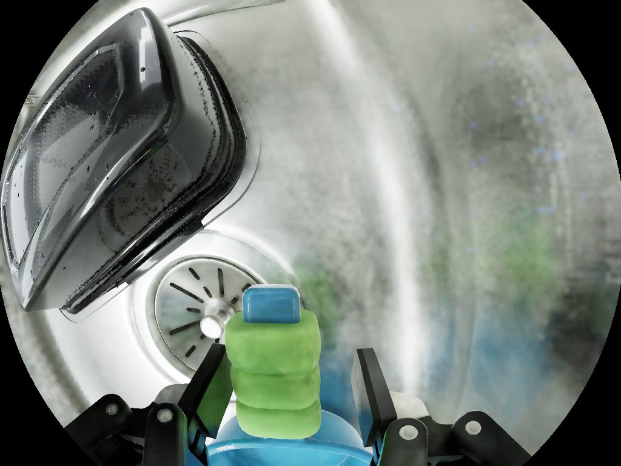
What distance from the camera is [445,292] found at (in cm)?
8.7

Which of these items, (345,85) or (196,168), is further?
(345,85)

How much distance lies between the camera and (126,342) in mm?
96

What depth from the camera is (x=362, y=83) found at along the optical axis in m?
0.094

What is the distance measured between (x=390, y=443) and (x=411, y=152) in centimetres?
10.9

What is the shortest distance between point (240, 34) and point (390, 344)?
21.4 centimetres

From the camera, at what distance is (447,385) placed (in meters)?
0.086

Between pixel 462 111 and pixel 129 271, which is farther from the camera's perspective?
pixel 129 271

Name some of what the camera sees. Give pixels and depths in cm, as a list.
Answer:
- black plastic takeaway tray (98, 225): 5.6 cm

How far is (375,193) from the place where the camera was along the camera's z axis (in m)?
0.102

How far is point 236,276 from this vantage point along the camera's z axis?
11.3 cm

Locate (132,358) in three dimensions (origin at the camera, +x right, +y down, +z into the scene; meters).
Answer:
(-0.124, 0.087, 0.097)

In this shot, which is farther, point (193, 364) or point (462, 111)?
point (193, 364)

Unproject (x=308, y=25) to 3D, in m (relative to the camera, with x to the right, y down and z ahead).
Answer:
(-0.001, -0.137, 0.096)

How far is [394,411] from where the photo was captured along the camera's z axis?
0.149ft

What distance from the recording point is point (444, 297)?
8.8 cm

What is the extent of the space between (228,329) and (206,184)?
0.203ft

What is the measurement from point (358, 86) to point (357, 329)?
5.17 inches
